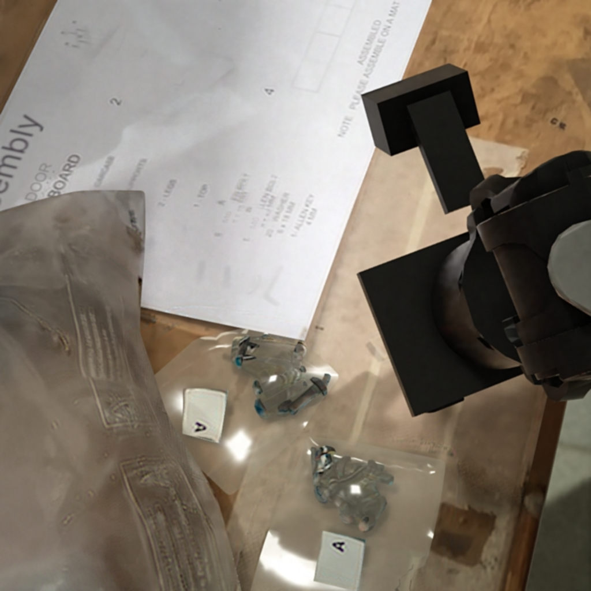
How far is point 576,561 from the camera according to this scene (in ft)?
4.938

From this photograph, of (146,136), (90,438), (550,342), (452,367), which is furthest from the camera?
(146,136)

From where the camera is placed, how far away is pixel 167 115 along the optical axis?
2.794 feet

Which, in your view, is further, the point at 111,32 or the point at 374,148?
the point at 111,32

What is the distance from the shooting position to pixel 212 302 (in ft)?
2.571

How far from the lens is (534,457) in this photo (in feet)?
2.395

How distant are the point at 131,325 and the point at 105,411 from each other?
0.064 m

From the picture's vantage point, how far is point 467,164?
2.101 ft

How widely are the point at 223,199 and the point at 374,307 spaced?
0.644ft

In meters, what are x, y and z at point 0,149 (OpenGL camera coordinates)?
(-0.164, 0.081, -0.853)

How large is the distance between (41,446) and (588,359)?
11.46 inches

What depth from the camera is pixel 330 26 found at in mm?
870

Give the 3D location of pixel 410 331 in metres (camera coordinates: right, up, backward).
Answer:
(0.048, -0.015, -0.644)

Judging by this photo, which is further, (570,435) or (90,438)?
(570,435)

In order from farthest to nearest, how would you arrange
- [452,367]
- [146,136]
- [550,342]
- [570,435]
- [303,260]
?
1. [570,435]
2. [146,136]
3. [303,260]
4. [452,367]
5. [550,342]

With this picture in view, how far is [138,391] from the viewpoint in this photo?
73.3cm

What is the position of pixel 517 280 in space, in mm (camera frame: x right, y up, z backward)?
(76, 5, -522)

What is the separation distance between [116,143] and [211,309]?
125mm

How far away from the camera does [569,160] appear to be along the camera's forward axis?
0.519m

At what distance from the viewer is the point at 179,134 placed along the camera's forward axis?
33.22 inches

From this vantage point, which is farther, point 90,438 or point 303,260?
point 303,260

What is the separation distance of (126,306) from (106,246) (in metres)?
0.032

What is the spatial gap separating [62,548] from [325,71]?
0.316 m
